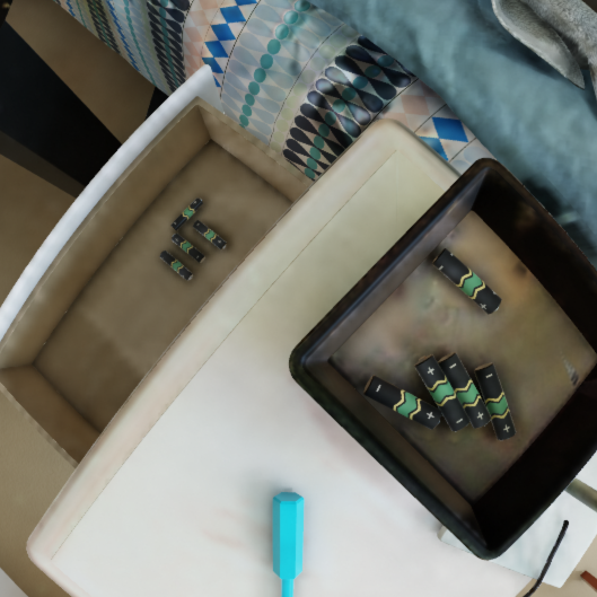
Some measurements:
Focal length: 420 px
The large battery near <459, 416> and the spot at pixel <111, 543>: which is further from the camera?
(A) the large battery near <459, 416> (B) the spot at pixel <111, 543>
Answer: (B)
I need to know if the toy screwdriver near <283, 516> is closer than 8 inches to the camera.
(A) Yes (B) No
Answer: (B)
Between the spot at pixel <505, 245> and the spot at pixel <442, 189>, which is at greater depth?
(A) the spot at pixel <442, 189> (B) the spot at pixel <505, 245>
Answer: (A)
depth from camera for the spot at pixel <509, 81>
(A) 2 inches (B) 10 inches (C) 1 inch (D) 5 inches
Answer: (B)
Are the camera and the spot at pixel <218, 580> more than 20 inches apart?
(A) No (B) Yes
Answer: (A)
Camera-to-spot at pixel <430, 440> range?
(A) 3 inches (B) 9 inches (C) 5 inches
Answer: (B)
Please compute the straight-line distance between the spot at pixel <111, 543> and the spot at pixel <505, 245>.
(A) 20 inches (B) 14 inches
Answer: (B)
